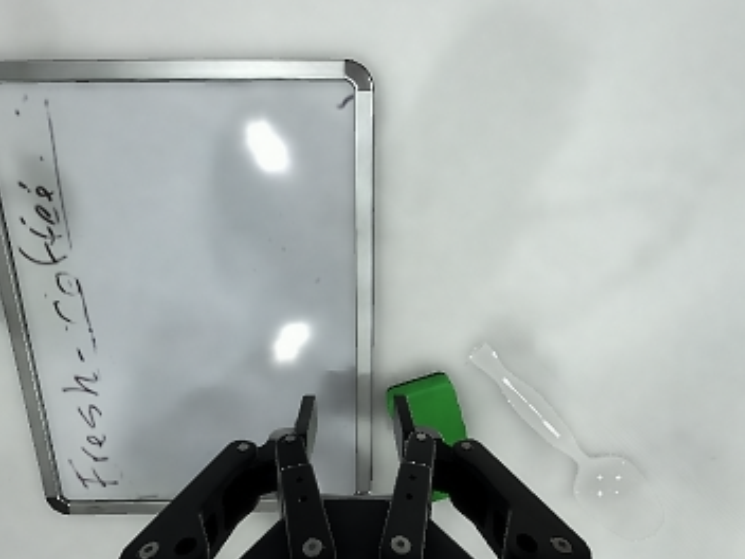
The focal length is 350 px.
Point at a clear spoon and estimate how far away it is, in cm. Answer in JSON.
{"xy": [614, 509], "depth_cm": 30.6}
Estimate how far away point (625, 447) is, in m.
0.312
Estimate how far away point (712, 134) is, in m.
0.259
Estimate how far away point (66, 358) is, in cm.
27.7
